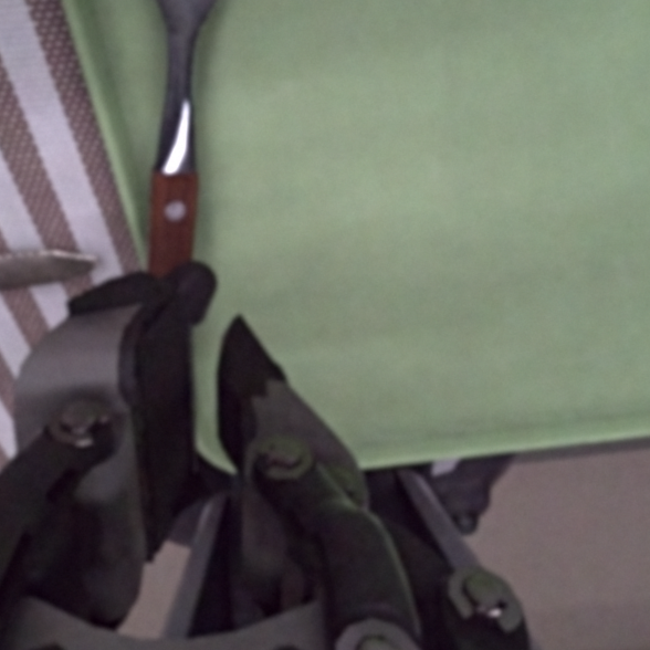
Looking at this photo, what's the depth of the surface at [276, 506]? 0.082 m
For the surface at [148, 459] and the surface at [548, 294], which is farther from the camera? the surface at [548, 294]
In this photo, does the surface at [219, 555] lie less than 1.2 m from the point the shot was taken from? yes
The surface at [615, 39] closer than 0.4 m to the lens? yes
